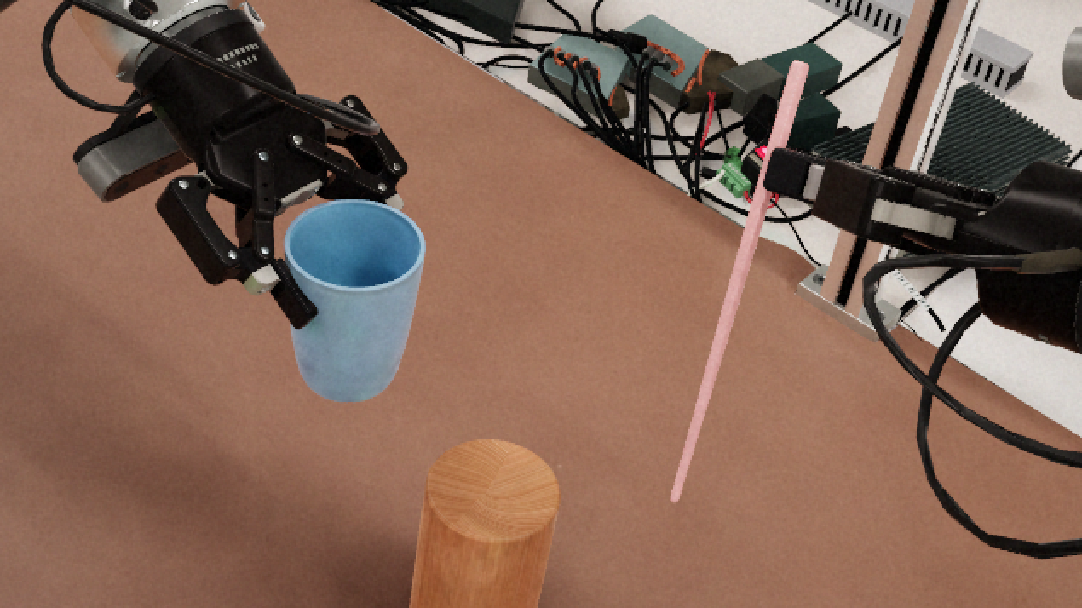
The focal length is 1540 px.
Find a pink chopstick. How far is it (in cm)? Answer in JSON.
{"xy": [782, 137], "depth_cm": 74.7}
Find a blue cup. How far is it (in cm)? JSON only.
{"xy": [377, 263], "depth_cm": 92.3}
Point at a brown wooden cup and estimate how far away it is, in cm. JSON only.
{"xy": [486, 527], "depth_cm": 89.6}
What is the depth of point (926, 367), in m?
1.261
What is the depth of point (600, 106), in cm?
149.1
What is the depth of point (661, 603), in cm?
103.0
